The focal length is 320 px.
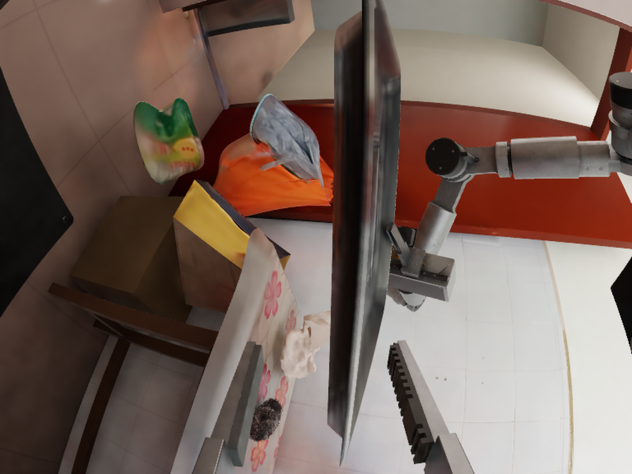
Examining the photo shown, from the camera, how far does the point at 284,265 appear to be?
0.982 meters

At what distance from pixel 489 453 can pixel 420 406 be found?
0.816m

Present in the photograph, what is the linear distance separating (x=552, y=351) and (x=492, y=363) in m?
0.213

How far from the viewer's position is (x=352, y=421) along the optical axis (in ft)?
0.730

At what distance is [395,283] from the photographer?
48.4 centimetres

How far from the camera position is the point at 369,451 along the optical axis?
660mm

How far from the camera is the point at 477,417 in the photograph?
2.184 ft

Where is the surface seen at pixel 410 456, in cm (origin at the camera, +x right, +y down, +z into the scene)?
(23.3, 54.3, 63.5)

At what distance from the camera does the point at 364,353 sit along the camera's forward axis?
0.981 feet

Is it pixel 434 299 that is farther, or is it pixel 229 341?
pixel 434 299

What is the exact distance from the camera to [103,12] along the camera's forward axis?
2.351 feet

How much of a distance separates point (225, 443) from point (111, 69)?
120.3 cm

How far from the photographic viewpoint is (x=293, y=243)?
112.4cm

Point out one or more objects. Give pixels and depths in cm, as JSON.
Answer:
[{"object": "grey pouch", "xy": [296, 157], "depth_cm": 95.6}, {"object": "white cloth", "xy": [304, 352], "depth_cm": 59.1}, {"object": "steel wool scourer", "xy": [258, 429], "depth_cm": 45.1}, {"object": "green packet", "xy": [167, 139], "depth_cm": 77.2}]

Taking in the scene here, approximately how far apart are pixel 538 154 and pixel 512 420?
68.7 cm

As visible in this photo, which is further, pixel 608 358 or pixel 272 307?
pixel 608 358

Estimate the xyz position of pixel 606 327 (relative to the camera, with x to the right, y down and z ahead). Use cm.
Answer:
(98.0, 30.5, 73.0)

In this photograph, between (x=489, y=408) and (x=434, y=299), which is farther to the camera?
(x=434, y=299)
